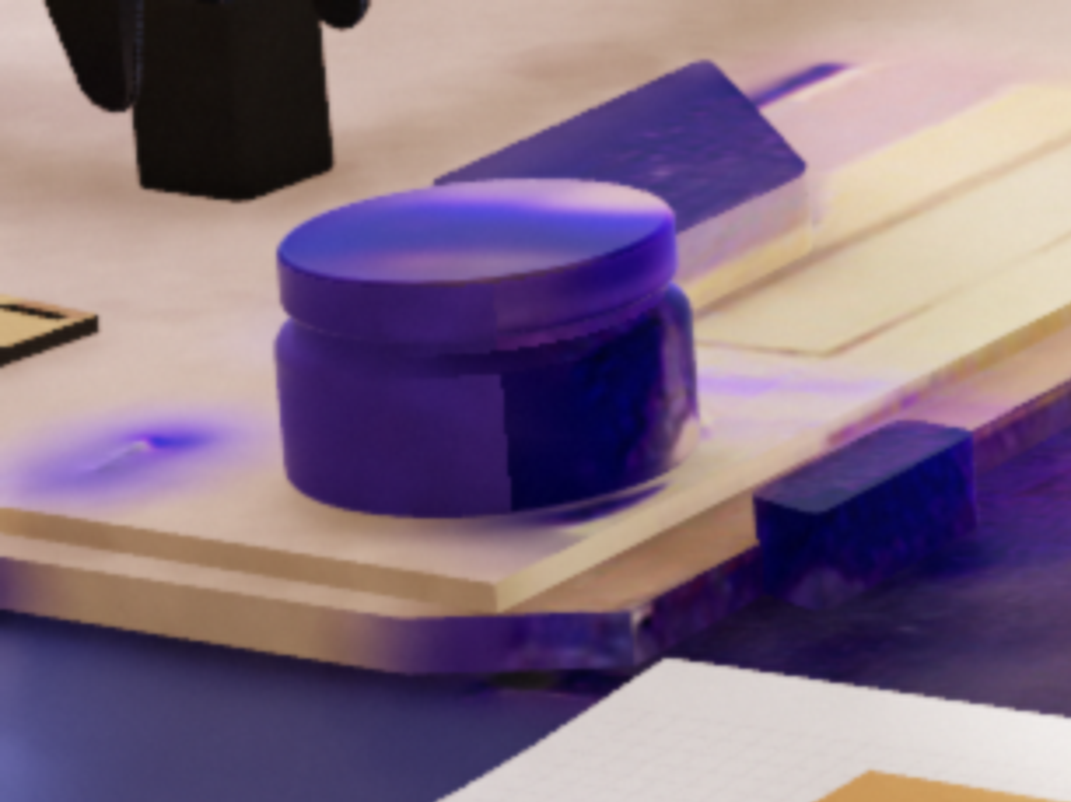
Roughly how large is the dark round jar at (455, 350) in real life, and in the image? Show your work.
Physical size ≈ 6.1 cm
Edges: (276, 367), (692, 329)
Apparent size = √((692 - 276)² + (367 - 329)²) = 418 px
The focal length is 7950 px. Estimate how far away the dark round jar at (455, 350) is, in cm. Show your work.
Distance = focal length · physical size / apparent size = 7950 · 6.1 / 418 = 116.0 cm
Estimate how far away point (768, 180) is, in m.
1.275
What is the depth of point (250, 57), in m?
1.327
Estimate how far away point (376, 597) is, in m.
1.134
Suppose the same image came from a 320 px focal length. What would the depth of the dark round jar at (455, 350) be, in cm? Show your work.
Distance = focal length · physical size / apparent size = 320 · 6.1 / 418 = 4.7 cm
